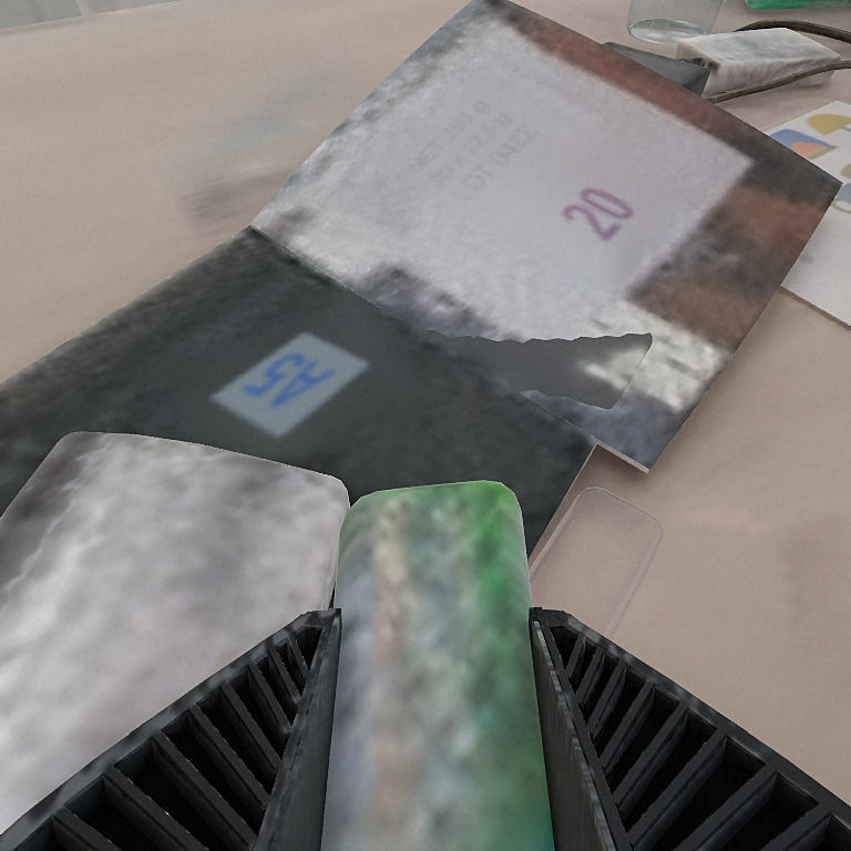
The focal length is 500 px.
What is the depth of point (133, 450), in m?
0.139
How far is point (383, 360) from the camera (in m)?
0.192
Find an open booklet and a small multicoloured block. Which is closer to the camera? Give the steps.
Open booklet: pixel (458, 197), depth ≈ 24.5 cm
Small multicoloured block: pixel (444, 639), depth ≈ 6.8 cm
Compare the depths: 6.8 < 24.5
Answer: small multicoloured block
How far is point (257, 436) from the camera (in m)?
0.172
